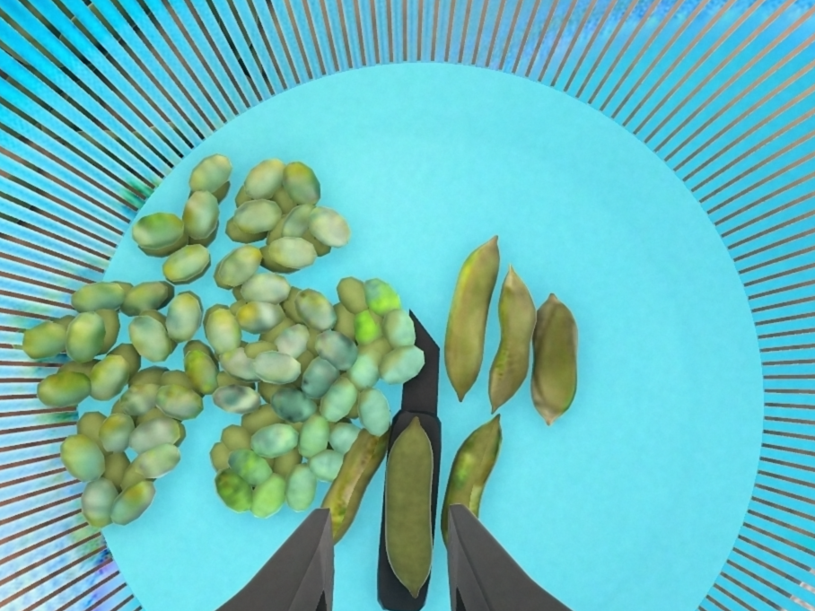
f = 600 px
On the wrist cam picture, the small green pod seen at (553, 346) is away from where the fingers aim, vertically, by 6mm up.
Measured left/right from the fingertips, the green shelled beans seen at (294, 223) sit 27mm to the left.
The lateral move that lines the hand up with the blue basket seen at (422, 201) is 10mm to the right.
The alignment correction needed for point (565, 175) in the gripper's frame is 55mm to the right and 50mm up.
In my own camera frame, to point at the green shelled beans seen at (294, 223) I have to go up.
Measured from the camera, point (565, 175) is 186mm away.
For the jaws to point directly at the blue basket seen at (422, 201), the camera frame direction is up.
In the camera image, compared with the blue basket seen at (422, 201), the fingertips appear lower.
